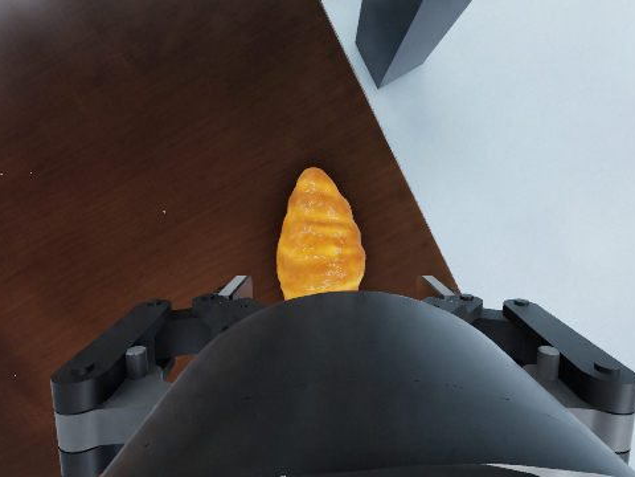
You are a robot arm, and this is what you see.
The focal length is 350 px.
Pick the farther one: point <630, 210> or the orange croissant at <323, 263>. Point <630, 210>
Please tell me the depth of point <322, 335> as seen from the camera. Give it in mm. 42 millimeters
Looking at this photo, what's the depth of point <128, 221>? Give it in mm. 307 millimeters
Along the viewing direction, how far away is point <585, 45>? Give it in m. 0.945 meters
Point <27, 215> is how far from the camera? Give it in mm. 310 millimeters
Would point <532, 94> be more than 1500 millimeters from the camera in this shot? No
